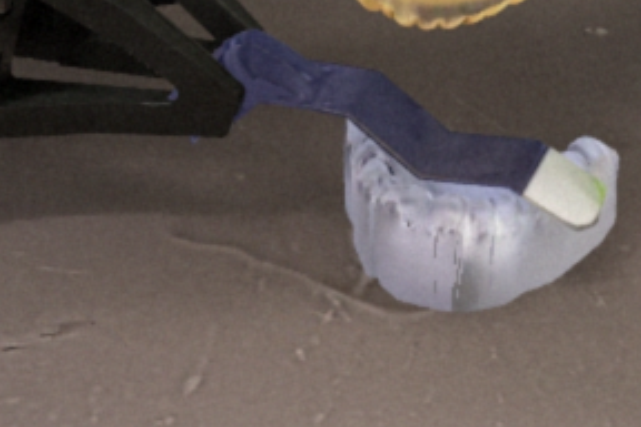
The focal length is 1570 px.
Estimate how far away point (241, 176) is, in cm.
44.0
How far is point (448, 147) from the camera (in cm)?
39.4
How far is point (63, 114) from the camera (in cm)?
39.5
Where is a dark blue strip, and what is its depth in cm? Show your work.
Pixel: (375, 116)
Edges: (224, 68), (604, 195)
Span in pixels = sqrt((604 - 224)^2 + (195 - 68)^2) = 401 px
Real span ≈ 9.9 cm
Depth = focal length * real span / span in pixels = 1570 * 9.9 / 401 = 38.8 cm
